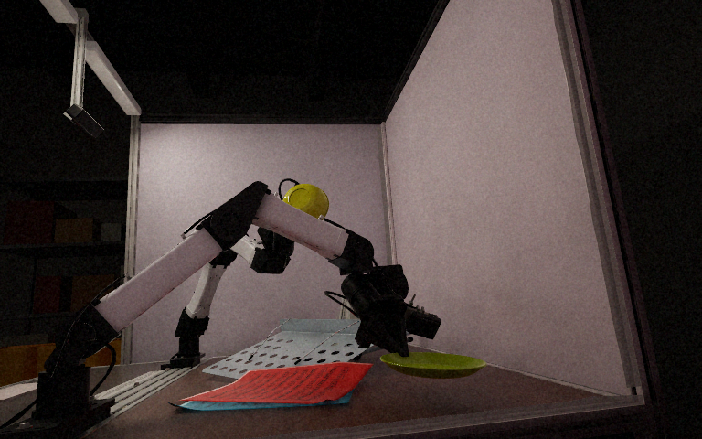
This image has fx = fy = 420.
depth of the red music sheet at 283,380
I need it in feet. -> Roughly 2.7 ft.
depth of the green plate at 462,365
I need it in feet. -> Roughly 2.1 ft.
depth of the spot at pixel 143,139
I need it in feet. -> Roughly 5.5 ft.
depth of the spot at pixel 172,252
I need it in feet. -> Roughly 2.2 ft.
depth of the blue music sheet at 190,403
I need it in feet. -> Roughly 2.4 ft.
